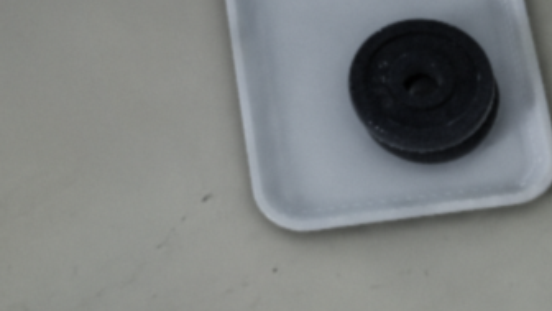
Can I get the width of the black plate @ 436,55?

I'd say 0.3 feet.

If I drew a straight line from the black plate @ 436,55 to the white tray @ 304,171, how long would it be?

Roughly 0.4 feet in a straight line.

